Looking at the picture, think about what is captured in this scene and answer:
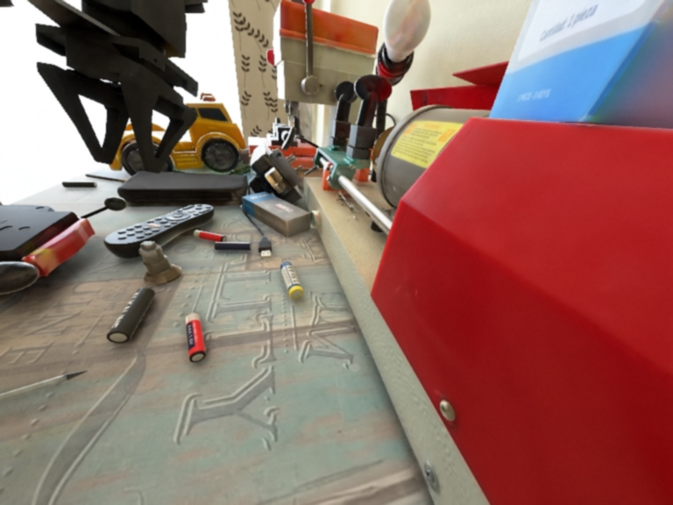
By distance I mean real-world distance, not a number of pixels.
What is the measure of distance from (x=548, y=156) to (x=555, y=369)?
0.067m

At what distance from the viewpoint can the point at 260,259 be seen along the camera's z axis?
280 millimetres

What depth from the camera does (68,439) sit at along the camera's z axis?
0.123m

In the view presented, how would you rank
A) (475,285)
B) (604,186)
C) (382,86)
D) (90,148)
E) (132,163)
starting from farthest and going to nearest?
(132,163), (382,86), (90,148), (475,285), (604,186)

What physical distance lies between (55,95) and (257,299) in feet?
0.840

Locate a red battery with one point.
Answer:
(194, 339)

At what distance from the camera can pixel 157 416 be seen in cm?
13.5

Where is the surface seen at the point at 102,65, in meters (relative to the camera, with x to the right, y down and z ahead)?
(-0.195, -0.156, 0.184)

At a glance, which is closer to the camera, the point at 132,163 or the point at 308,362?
the point at 308,362

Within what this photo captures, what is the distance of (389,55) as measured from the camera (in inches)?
10.80

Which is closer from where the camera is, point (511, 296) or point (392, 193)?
point (511, 296)

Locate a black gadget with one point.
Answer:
[43,241]

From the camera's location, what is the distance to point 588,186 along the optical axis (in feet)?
0.210

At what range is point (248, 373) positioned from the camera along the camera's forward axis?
0.162 meters

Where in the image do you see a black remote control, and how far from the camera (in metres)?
[169, 231], 0.275 metres

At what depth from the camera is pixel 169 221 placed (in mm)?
291

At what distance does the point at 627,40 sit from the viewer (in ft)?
0.205

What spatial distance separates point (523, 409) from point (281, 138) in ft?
1.741

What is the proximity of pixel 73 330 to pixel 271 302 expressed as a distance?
15.2 cm

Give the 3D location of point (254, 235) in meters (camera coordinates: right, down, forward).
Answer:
(-0.121, -0.025, 0.327)
